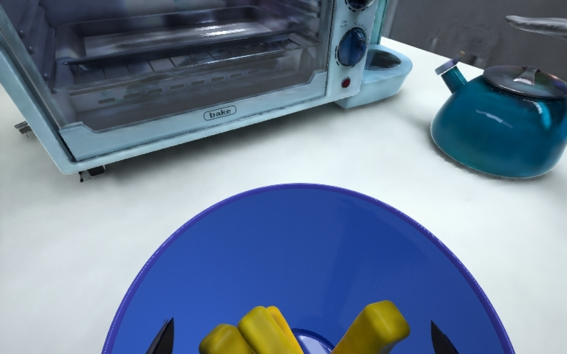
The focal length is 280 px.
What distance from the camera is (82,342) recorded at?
0.16 m

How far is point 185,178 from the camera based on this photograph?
10.61 inches

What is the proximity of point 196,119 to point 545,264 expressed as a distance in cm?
30.1

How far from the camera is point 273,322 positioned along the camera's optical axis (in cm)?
9.2

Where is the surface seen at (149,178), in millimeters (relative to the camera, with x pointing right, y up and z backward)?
(-129, -1, -269)

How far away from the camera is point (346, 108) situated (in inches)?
14.43

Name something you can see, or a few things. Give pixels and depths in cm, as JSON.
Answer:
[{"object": "yellow fry", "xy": [373, 336], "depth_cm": 7.8}, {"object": "kettle lid", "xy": [532, 77], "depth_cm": 25.2}]

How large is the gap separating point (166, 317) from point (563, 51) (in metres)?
1.07

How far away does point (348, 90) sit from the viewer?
332 mm

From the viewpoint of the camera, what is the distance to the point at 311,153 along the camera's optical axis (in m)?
0.30

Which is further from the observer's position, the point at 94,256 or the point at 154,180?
the point at 154,180

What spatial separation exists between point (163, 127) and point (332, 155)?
0.553ft

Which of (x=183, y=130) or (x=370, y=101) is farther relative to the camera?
(x=370, y=101)

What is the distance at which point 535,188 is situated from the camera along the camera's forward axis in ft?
0.87

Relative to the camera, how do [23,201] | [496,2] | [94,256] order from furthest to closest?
[496,2]
[23,201]
[94,256]

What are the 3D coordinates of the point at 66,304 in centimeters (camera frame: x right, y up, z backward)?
(-13.9, -8.2, -17.8)

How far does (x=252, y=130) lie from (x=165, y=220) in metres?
0.15

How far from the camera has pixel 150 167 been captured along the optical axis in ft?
0.92
